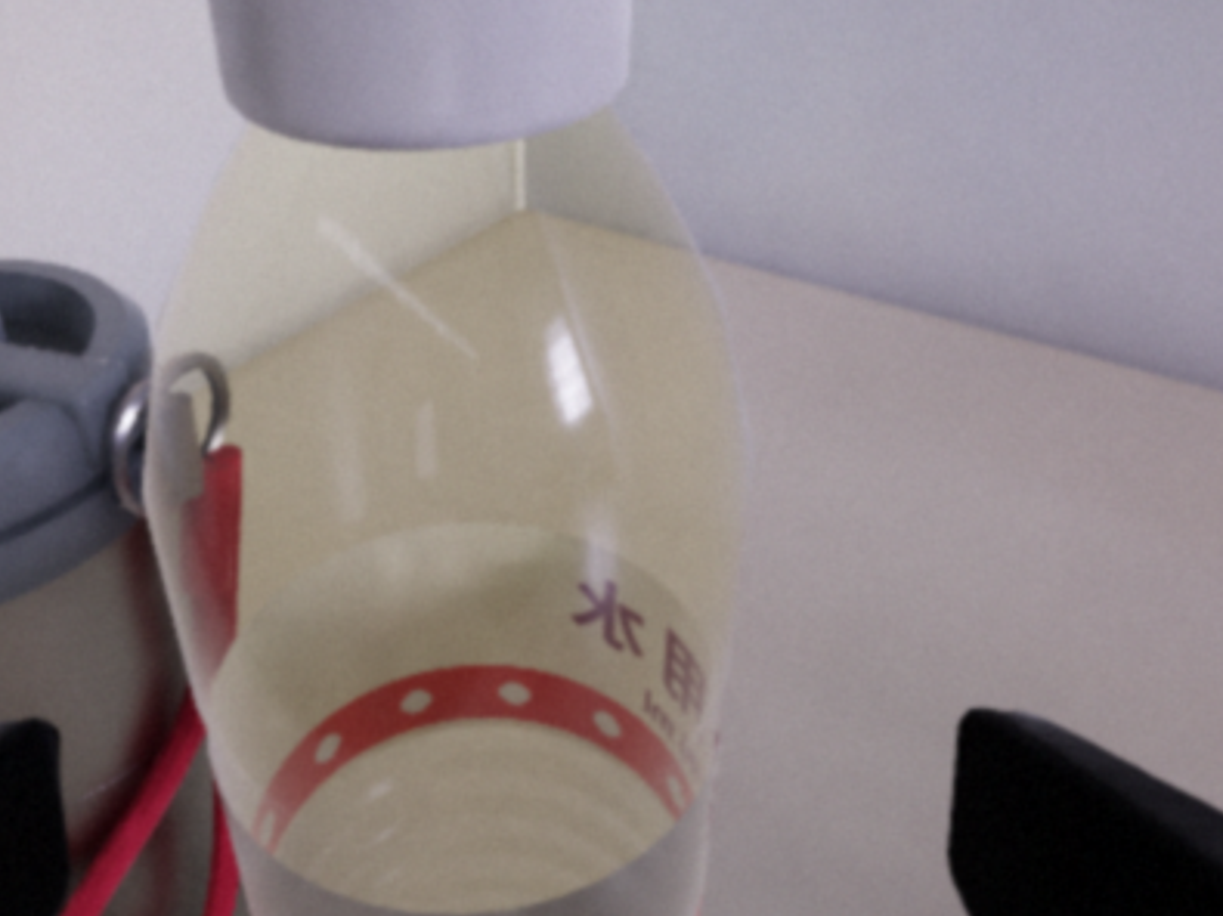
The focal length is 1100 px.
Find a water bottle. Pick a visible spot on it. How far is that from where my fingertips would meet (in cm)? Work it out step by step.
Where the fingertips would meet: pixel (526, 811), depth ≈ 11.8 cm
Water bottle: pixel (407, 320), depth ≈ 7.5 cm
Ahead = object depth − fingertip depth = 7.5 − 11.8 = -4.3 cm
Right of the fingertips ≈ -0.9 cm
Down from the fingertips ≈ -4.9 cm
Straight-line distance = √(ahead² + right² + down²) = √((-4.3)² + (-0.9)² + (-4.9)²) = 6.6 cm
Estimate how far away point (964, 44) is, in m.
0.421
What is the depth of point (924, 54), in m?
0.431
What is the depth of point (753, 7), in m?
0.464
